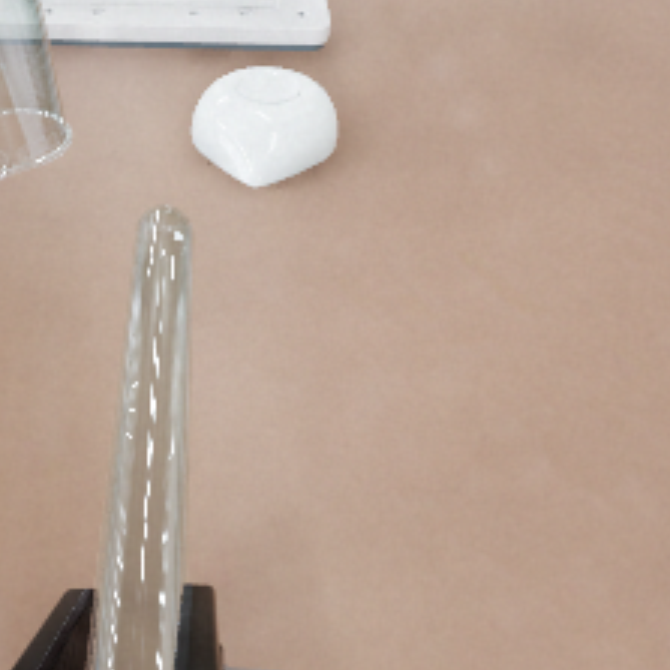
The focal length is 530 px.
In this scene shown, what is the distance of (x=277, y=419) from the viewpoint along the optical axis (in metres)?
0.163

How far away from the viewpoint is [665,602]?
15.2 centimetres

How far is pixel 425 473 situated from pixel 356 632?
5.1cm

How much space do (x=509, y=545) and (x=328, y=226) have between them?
0.447 ft

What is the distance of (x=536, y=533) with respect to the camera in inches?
6.18

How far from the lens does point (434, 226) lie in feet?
0.790

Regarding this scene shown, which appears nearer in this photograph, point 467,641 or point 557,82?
point 467,641

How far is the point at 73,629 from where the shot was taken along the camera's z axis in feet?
0.229

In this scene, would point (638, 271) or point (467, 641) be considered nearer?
point (467, 641)

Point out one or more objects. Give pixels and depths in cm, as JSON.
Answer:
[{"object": "small white bowl", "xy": [241, 112], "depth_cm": 23.5}]

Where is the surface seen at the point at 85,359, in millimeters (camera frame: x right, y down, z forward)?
(-85, 9, 162)

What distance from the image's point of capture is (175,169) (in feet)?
0.780

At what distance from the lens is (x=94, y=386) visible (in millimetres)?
155

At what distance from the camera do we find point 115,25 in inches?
11.54

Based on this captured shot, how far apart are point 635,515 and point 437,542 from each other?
58 mm

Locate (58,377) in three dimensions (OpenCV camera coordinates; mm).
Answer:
(-91, 15, 155)

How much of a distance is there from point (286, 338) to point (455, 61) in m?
0.228
